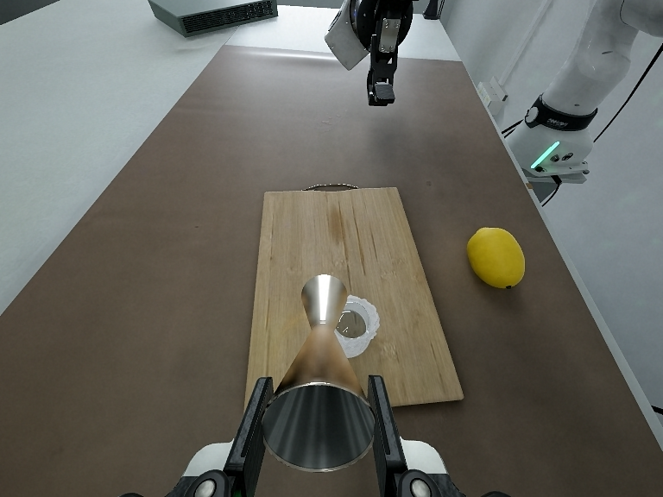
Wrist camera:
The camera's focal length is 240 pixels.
From where this photo was taken, how far away is the yellow lemon at (501, 270)?
[A] 12.1 inches [B] 20.5 inches [C] 34.9 inches
A
Quick one: depth of the metal jigger at (320, 413)?
[A] 7.9 inches [B] 4.7 inches
B
Compared with the surface at (337, 110), is the surface at (177, 470) closer to the camera?
[A] Yes [B] No
A
Give me the range from the camera to the surface at (244, 209).
[A] 78.3 inches [B] 35.7 inches [C] 16.3 inches [D] 7.5 inches
C
The surface at (543, 180) and the surface at (556, 134): which is further from the camera?
[A] the surface at (556, 134) [B] the surface at (543, 180)
B
Let me know the depth of the surface at (158, 160).
[A] 78.7 inches [B] 18.7 inches [C] 161.4 inches [D] 38.3 inches
B
How far do you reckon the yellow lemon at (501, 270) is from the metal jigger at (320, 413)?
[A] 7.8 inches [B] 11.7 inches
B
